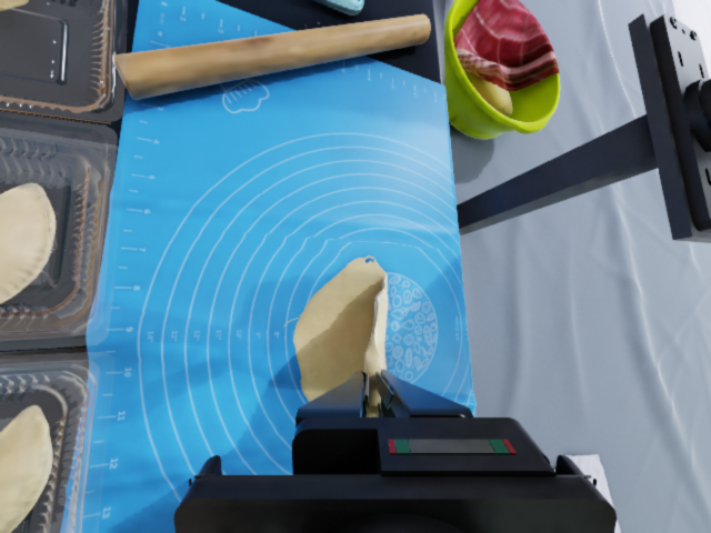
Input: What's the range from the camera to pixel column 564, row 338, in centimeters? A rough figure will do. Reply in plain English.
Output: Maybe 64 cm.
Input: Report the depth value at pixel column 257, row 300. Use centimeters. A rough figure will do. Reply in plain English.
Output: 22 cm from the camera.
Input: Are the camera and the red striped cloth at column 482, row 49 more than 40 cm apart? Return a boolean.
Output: True
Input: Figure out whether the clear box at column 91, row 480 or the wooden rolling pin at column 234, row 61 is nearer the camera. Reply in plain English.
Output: Closer: the clear box
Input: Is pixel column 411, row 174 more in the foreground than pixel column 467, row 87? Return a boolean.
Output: True
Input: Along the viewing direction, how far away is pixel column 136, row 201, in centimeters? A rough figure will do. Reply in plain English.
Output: Pixel column 136, row 201 sits about 20 cm away.
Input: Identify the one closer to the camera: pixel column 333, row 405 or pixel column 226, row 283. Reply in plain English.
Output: Pixel column 333, row 405 is in front.
